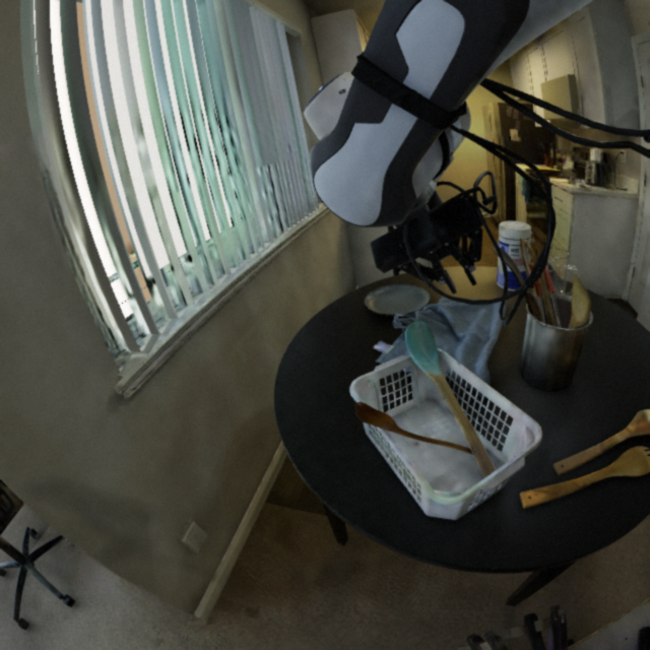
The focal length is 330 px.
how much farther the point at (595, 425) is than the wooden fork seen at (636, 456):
10.1 cm
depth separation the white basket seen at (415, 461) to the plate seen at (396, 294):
53.4 cm
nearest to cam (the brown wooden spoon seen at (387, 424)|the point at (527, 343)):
the brown wooden spoon seen at (387, 424)
